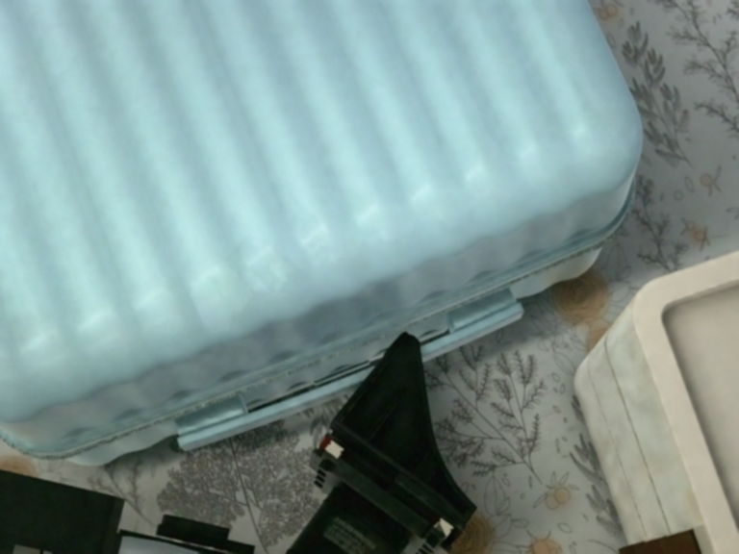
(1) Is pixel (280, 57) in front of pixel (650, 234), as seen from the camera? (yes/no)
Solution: yes
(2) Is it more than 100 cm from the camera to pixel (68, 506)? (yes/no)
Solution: no
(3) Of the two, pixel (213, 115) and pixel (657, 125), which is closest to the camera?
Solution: pixel (213, 115)
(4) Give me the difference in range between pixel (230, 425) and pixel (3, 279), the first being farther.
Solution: approx. 13.7 cm
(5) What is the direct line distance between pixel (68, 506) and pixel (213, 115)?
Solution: approx. 24.6 cm
